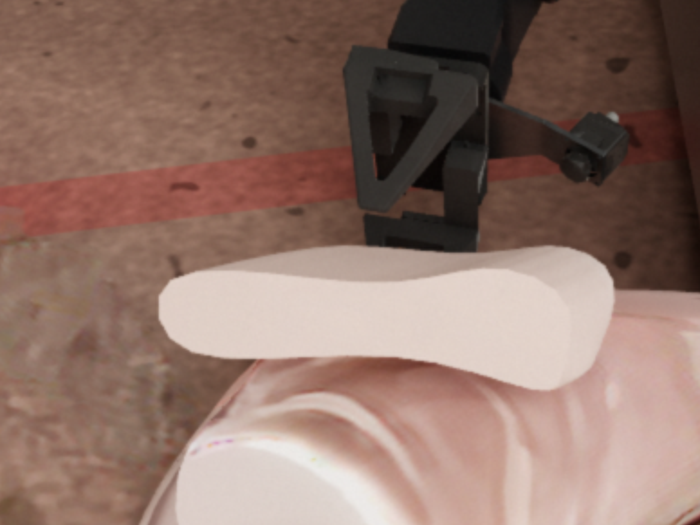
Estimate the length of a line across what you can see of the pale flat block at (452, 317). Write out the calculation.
True span ~ 19.3 cm
Opposite edges: (158, 317), (611, 317)
Span in pixels = 611 - 158 = 453 px
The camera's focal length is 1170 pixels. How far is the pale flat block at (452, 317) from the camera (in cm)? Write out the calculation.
Distance = focal length * true span / span in pixels = 1170 * 19.3 / 453 = 49.8 cm
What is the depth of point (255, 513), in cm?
50.0
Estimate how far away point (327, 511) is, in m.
0.494
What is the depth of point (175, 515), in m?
0.504
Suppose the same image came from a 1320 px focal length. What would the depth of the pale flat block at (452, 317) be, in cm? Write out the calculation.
Distance = focal length * true span / span in pixels = 1320 * 19.3 / 453 = 56.2 cm
